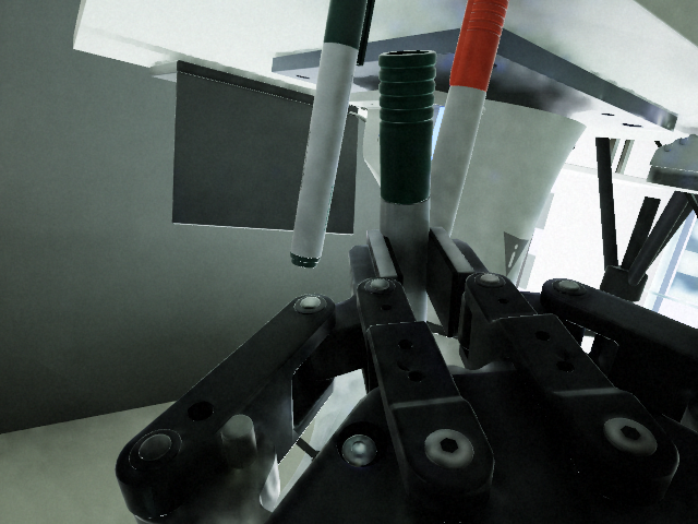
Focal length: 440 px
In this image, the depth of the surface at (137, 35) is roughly 511 mm.
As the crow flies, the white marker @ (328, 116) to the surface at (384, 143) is 90 mm.
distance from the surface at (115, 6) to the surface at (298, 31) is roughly 172 mm
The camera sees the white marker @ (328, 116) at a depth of 213 mm.
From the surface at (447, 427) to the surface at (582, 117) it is 415 mm.
